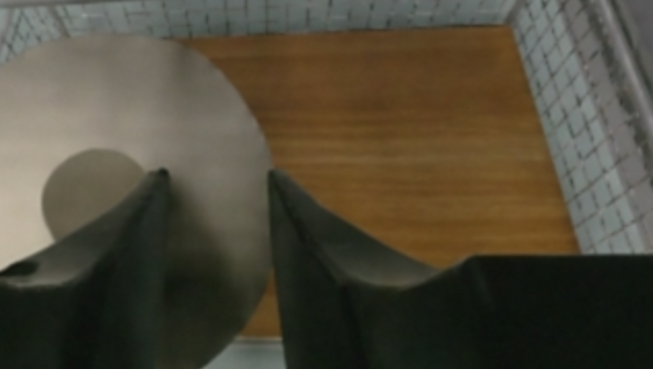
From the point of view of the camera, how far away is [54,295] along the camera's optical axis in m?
0.06

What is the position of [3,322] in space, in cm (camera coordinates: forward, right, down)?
(4.3, -3.1, 1.3)

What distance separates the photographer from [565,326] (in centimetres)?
3.9

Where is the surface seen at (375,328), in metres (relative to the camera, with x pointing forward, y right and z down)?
(0.062, 0.004, 0.016)

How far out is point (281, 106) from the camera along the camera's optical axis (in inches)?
11.97

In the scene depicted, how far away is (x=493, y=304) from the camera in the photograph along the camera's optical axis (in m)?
0.04

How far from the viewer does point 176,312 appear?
0.14m

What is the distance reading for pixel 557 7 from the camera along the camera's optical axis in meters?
0.37

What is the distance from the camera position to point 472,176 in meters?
0.30

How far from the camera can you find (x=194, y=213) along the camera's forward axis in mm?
143

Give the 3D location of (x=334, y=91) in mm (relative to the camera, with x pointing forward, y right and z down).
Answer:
(312, -1, -59)

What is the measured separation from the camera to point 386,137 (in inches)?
11.92
